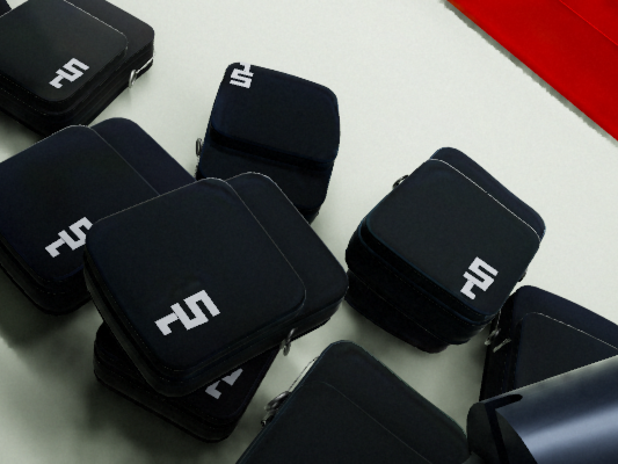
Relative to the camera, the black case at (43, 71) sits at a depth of 61cm.
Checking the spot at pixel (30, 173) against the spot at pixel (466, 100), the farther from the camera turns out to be the spot at pixel (466, 100).
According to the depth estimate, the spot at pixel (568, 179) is 83cm from the camera.
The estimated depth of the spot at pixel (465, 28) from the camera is 97cm.
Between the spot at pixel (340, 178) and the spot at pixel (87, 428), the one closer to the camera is the spot at pixel (87, 428).
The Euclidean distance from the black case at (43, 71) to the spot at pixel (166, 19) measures 23cm.
